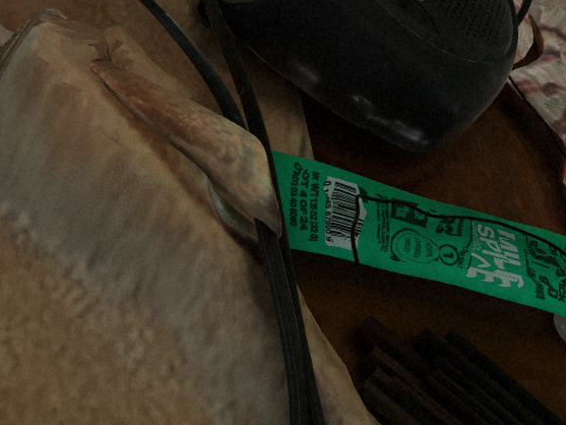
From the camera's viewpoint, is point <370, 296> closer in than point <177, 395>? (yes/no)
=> no
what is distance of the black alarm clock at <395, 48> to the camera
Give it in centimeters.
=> 27.5
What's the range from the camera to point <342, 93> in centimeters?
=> 28.4
